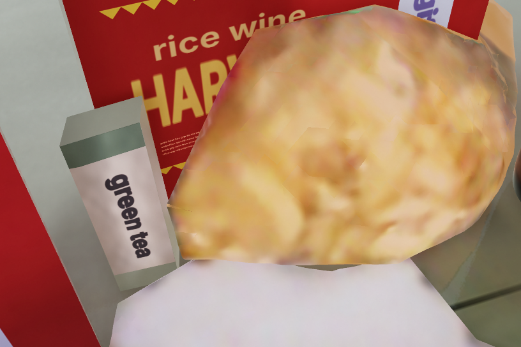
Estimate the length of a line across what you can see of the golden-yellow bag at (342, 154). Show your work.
True size ≈ 16.0 cm
Edge pixels: (334, 13), (349, 263)
Size in the image = √((349 − 334)² + (263 − 13)²) = 250 px
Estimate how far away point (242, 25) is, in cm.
33.1
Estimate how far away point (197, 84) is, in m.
0.345
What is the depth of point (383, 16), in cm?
35.4
